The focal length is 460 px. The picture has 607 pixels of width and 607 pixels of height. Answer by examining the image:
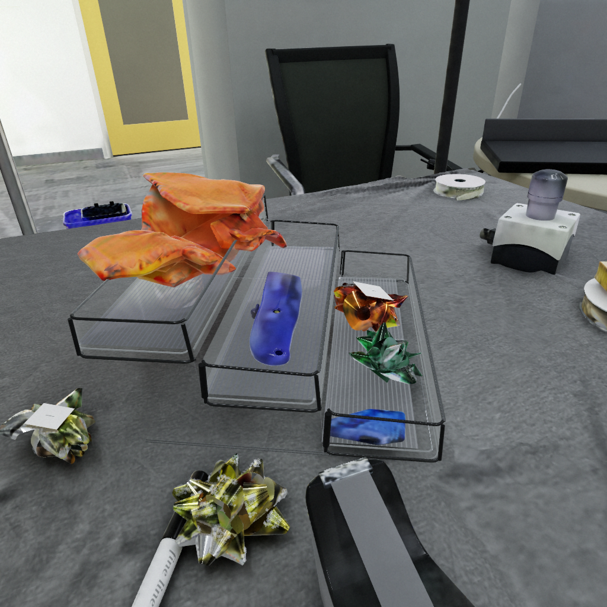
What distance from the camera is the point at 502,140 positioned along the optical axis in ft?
3.78

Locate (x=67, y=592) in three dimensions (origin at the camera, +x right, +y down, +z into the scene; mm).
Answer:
(-119, 146, 233)

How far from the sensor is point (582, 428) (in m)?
0.32

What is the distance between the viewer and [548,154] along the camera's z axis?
40.01 inches

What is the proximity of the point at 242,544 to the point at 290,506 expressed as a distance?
0.142 ft

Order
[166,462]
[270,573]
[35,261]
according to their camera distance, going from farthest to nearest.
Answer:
[35,261] → [166,462] → [270,573]

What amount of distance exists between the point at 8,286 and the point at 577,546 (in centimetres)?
58.0

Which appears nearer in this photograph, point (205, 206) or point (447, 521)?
point (447, 521)

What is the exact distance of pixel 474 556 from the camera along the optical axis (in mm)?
244

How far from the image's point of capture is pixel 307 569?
0.790 feet

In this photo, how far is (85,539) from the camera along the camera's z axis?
0.26 metres

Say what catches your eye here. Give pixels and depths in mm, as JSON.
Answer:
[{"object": "gold gift bow", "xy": [207, 518], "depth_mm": 239}, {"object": "chair", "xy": [319, 133], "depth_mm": 1526}, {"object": "orange cloth", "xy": [193, 220], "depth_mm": 425}, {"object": "emergency stop box", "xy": [530, 236], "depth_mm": 509}, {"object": "orange-red gift bow", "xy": [371, 306], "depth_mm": 393}]

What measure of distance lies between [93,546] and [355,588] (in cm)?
15.3

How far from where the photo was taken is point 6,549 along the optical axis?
0.833 ft

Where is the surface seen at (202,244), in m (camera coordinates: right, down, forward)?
(-0.084, -0.049, 0.382)

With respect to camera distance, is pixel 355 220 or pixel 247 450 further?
pixel 355 220

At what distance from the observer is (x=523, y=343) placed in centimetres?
41.0

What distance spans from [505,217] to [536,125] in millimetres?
761
